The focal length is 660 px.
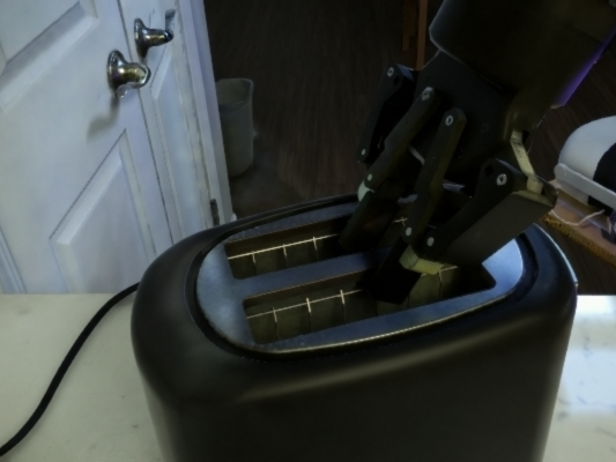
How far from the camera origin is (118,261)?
3.483 ft

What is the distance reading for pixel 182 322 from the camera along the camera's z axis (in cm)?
33.9

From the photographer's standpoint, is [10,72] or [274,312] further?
[10,72]

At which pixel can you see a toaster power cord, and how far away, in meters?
(60,370), 0.563 meters

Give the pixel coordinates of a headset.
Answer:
[610,163]

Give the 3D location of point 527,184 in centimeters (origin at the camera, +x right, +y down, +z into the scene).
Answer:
(9.2, -2.0, 28.2)

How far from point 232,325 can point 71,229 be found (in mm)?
646

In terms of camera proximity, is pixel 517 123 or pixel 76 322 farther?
pixel 76 322

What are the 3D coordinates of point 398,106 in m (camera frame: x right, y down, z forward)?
(0.053, -0.073, 0.392)

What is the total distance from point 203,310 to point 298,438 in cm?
8.1

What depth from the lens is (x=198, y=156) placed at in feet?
5.49

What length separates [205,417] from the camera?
12.13 inches

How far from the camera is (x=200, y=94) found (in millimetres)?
1652

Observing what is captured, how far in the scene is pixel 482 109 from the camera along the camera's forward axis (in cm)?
30.6

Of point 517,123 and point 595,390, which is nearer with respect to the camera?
point 517,123

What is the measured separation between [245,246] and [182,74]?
1206 millimetres

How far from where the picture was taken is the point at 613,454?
0.48 m

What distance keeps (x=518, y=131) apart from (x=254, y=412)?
176 mm

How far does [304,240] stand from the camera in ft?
1.33
